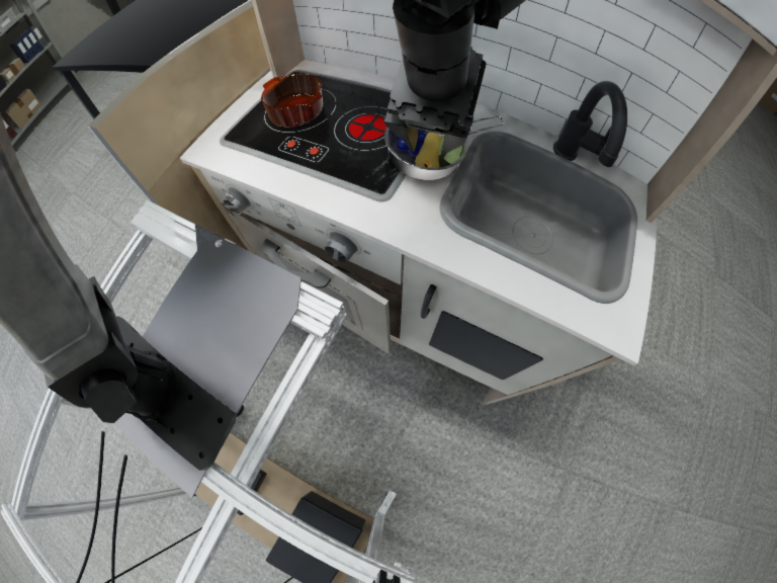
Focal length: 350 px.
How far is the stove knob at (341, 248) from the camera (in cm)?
42.0
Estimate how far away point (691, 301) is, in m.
1.045
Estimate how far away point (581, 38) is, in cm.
29.2
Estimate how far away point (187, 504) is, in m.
0.828
